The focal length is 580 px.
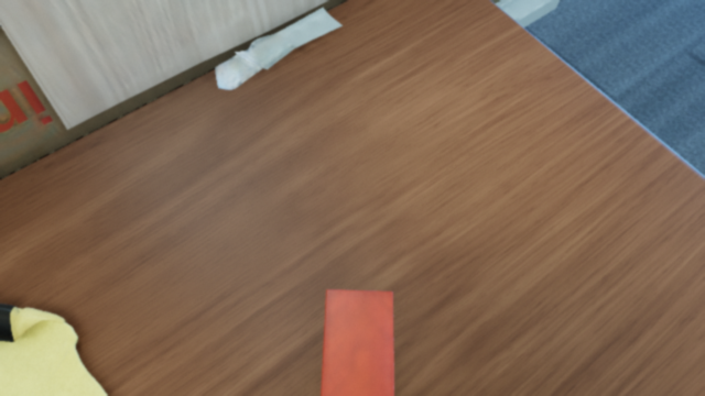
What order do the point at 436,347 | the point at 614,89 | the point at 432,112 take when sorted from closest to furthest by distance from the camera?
the point at 436,347, the point at 432,112, the point at 614,89

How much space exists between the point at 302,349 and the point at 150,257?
0.323 feet

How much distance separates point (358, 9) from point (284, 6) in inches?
2.18

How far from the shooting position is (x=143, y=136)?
0.355m

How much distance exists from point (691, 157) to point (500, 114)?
1.044 metres

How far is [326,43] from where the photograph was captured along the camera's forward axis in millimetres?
398

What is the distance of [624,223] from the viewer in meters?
0.333

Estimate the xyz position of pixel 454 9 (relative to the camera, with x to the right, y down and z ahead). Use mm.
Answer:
(74, -137, 418)

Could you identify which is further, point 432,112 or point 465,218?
point 432,112

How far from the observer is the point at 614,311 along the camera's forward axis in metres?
0.306

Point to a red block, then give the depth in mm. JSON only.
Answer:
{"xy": [371, 353], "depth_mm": 229}

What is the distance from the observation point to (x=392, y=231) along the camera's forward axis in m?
0.327

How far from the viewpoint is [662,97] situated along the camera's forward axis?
129.3 cm

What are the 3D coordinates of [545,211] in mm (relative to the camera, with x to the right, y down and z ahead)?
(112, 8, 336)

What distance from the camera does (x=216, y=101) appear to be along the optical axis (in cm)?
37.0

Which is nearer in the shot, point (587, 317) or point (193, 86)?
point (587, 317)

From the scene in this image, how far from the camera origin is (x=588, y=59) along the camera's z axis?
1.345 meters

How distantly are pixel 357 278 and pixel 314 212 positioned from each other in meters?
0.047
